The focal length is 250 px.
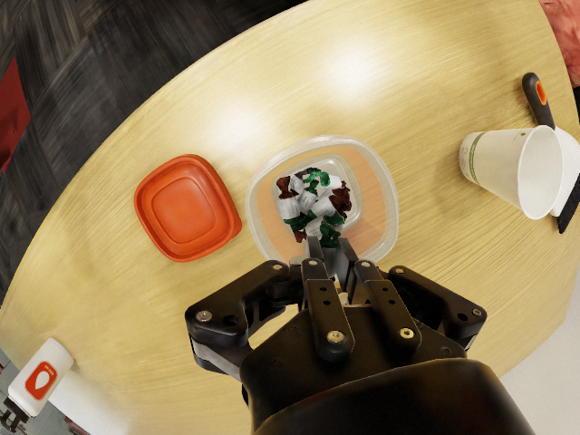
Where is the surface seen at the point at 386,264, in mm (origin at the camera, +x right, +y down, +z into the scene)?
(118, 57, 287)

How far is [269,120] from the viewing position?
23.5 cm

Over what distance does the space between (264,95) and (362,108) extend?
0.10m

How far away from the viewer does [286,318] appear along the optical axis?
313 millimetres

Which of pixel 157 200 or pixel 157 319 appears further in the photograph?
pixel 157 319

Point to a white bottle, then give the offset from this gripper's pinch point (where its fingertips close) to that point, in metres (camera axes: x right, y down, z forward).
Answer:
[51, 352], offset (-0.589, 0.298, 0.158)

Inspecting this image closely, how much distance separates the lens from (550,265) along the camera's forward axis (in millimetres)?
300

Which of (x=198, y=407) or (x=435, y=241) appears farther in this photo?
(x=198, y=407)

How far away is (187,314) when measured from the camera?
0.261ft

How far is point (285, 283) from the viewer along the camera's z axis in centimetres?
11.7

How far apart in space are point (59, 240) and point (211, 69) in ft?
1.16

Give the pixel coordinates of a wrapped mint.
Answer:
(309, 191)

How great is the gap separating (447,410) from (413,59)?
294 millimetres

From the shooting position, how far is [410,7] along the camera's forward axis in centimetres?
18.7

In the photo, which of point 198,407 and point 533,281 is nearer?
point 533,281

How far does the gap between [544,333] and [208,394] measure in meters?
0.87

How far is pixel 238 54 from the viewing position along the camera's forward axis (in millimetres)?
212

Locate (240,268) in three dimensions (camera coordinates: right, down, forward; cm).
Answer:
(-5.9, 6.1, 28.8)

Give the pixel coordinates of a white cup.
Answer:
[522, 170]

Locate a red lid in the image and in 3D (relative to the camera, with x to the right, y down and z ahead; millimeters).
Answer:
(178, 220), at (-125, 4, 262)

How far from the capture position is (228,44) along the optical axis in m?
0.21
